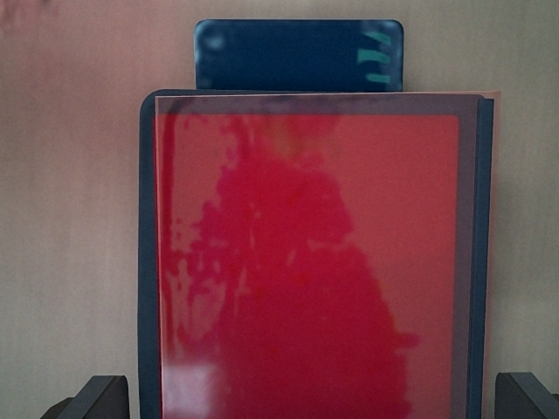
the depth at the surface at (88, 103)?
A) 38.6 cm
B) 18.9 cm
B)
please estimate depth for the surface at (545, 339)
A) 4.5 cm
B) 9.3 cm
C) 39.7 cm
D) 19.2 cm
D)
Between the surface at (110, 185) and the surface at (252, 69), which is further from where the shot was taken?
A) the surface at (110, 185)
B) the surface at (252, 69)
A)
For this image, determine the depth of the surface at (86, 373).
A) 19.8 cm
B) 12.8 cm
A)
How far into the scene is the surface at (20, 256), counting from the camera?
A) 19.5 cm
B) 137.0 cm
C) 37.3 cm
D) 71.5 cm
A)
Using depth, how far is the surface at (20, 256) from the surface at (335, 16)?
A) 12.2 cm
B) 19.8 cm
C) 7.6 cm
A)
how far is it the surface at (88, 103) to the surface at (252, 69)
A) 6.7 cm
B) 10.7 cm
C) 4.2 cm
A)
How far is the surface at (335, 16) from me, looking through this camera?
A) 18.3 cm
B) 34.0 cm
A)
